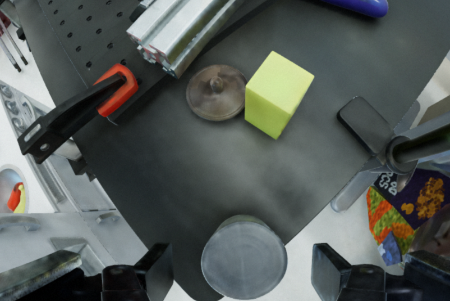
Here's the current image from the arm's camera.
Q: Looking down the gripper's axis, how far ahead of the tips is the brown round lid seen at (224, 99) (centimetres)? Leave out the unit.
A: 6.8
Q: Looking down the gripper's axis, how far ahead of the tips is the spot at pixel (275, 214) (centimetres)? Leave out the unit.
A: 6.6
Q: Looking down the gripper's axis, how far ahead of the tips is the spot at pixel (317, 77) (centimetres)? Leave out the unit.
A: 8.3
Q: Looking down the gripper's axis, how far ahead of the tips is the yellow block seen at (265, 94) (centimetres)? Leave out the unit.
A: 1.6
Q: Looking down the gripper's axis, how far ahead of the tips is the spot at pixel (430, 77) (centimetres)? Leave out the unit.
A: 8.5
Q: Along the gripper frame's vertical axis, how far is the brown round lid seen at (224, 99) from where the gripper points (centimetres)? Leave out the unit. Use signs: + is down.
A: -9.2
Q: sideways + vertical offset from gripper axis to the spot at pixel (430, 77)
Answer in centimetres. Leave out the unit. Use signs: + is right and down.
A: [19.1, -12.4]
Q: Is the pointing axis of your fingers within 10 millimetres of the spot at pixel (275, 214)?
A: no
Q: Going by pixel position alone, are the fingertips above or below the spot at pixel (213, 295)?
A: above
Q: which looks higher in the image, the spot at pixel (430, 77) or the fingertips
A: the spot at pixel (430, 77)
